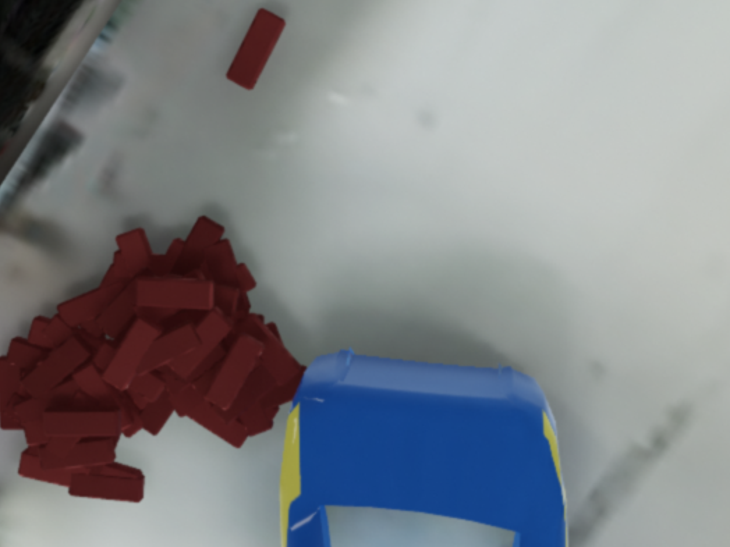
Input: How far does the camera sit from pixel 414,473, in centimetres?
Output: 16.4
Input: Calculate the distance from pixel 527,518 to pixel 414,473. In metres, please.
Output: 0.020
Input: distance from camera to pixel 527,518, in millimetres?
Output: 164
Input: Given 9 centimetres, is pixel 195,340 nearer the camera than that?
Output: No.
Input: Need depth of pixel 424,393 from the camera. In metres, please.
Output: 0.165
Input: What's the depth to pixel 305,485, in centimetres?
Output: 16.8
